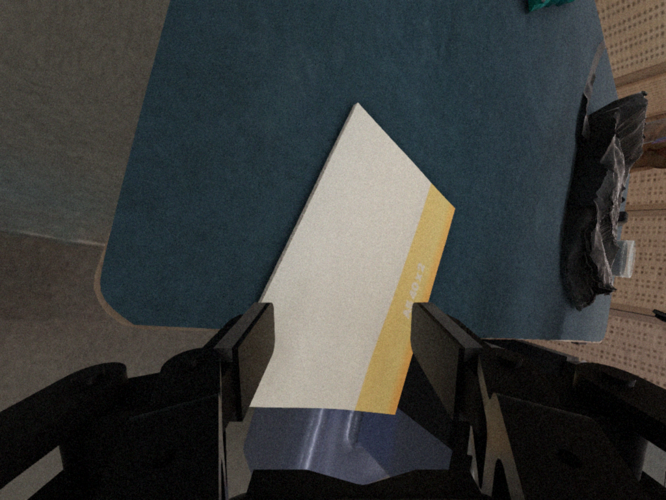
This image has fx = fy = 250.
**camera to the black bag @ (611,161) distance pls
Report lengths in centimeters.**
48.7 cm

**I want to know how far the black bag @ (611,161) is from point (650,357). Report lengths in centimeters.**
116.6 cm

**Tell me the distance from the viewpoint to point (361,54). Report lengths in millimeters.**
188 mm

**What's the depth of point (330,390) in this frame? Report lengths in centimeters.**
18.1 cm

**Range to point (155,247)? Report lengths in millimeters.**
124 mm

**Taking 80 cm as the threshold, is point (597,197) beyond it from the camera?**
no

